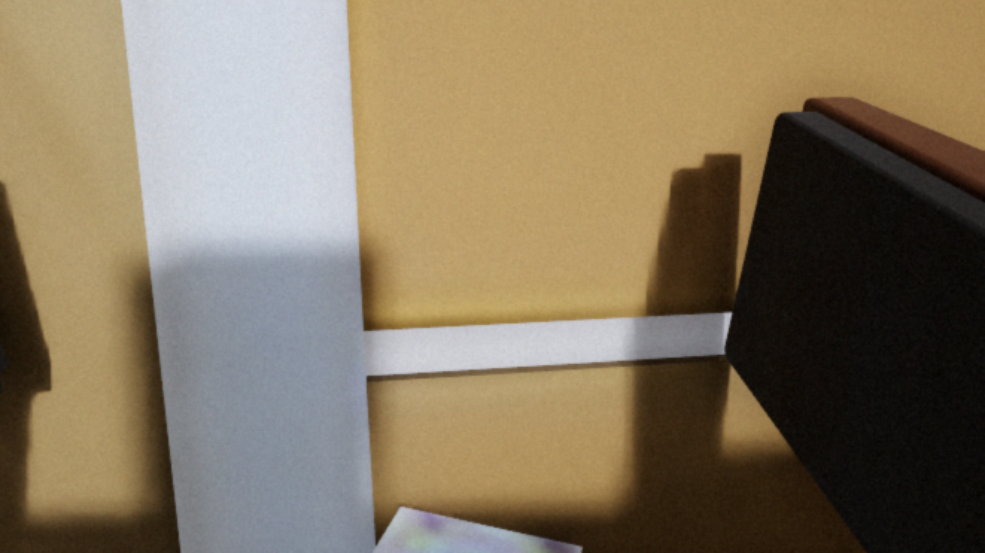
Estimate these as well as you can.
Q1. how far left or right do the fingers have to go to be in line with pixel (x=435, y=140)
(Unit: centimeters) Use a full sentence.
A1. The lateral offset of pixel (x=435, y=140) from the gripper fingertips is 0.8 cm to the right.

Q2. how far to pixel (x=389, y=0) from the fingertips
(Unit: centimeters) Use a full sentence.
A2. The separation between the fingertips and pixel (x=389, y=0) measures 2.7 cm.

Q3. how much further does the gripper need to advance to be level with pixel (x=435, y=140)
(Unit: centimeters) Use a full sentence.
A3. The along-axis distance from the fingertips to pixel (x=435, y=140) works out to 1.5 cm.

